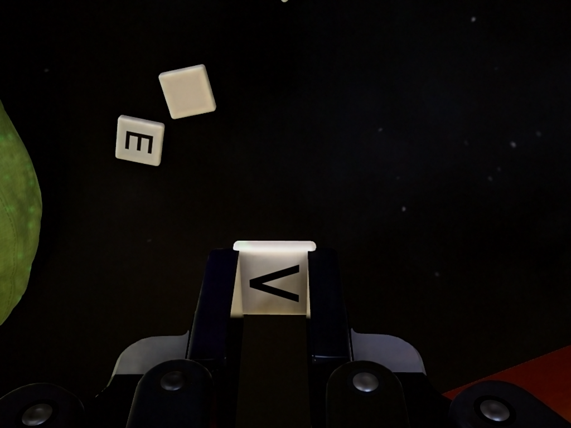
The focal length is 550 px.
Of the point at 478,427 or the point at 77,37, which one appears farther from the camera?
the point at 77,37

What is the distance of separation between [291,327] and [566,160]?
14.9cm

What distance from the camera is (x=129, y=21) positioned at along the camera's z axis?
21.1 centimetres

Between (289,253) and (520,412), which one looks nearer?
(520,412)

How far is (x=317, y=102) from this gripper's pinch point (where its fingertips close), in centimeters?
11.4

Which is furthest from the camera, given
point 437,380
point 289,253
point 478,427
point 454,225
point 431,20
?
point 437,380

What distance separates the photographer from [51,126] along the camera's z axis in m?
0.232

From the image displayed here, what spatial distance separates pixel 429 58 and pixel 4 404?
188mm

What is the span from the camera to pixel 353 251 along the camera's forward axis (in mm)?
260

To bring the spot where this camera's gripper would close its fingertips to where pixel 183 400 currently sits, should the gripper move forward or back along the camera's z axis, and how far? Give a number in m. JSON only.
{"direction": "back", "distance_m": 0.048}

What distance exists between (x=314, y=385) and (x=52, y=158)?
0.608 feet

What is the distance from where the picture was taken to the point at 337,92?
0.223 m

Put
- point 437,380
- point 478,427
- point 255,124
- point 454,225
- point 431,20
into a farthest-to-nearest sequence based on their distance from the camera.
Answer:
point 437,380 → point 454,225 → point 255,124 → point 431,20 → point 478,427

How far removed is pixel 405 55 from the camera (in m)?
0.215

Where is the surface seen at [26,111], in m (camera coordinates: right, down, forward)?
(-0.107, -0.042, 0.228)

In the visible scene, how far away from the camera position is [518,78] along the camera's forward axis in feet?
0.719

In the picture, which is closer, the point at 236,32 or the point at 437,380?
the point at 236,32

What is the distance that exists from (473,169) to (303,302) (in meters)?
0.140

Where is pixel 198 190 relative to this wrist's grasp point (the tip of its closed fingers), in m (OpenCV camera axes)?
(-0.036, -0.027, 0.115)

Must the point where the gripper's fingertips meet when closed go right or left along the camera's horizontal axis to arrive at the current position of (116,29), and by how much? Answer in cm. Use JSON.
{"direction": "left", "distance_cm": 6.2}

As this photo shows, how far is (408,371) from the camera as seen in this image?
0.094 meters

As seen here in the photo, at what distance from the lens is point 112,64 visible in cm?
21.9

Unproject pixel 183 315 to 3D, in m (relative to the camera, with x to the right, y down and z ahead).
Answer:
(-0.051, 0.051, 0.279)

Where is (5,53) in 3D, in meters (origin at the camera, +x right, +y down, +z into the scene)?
(-0.109, -0.063, 0.217)

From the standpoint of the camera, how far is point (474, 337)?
0.284 metres

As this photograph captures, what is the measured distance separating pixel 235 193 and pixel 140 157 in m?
0.043

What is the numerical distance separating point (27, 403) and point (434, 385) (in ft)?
0.846
